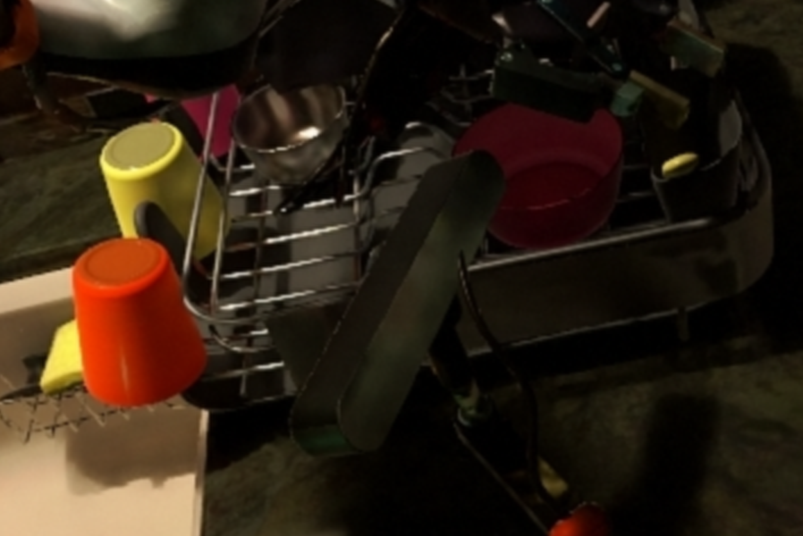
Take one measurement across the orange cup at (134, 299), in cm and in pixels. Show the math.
Physical span ≈ 10.3 cm
Opposite edges: (126, 239), (150, 404)
Span in pixels = √((150 - 126)² + (404 - 239)²) = 167 px
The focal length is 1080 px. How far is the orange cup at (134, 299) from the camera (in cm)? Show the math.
Depth = focal length × physical span / span in pixels = 1080 × 10.3 / 167 = 66.6 cm
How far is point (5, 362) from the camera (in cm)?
95.3
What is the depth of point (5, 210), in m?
0.97
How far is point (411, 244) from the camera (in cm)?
51.1
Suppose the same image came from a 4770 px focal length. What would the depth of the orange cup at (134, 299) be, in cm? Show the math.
Depth = focal length × physical span / span in pixels = 4770 × 10.3 / 167 = 294.2 cm
